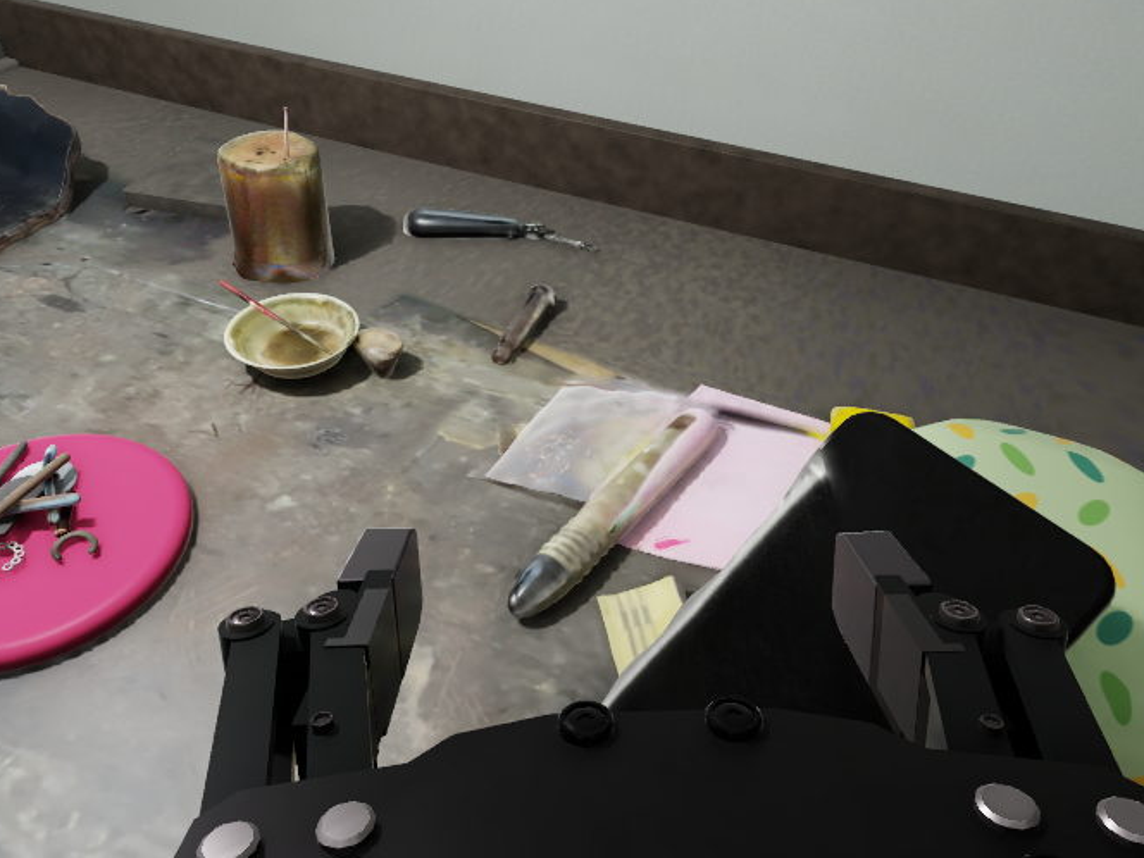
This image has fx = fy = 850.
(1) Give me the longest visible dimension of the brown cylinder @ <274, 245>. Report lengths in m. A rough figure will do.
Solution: I'd put the brown cylinder @ <274, 245> at 0.09 meters.
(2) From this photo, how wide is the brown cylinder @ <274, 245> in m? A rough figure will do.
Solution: Around 0.06 meters, I'd say.
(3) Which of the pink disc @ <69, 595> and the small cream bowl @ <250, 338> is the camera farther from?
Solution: My answer is the small cream bowl.
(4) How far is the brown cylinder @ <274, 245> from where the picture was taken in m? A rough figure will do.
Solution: The brown cylinder @ <274, 245> sits about 0.52 meters away.
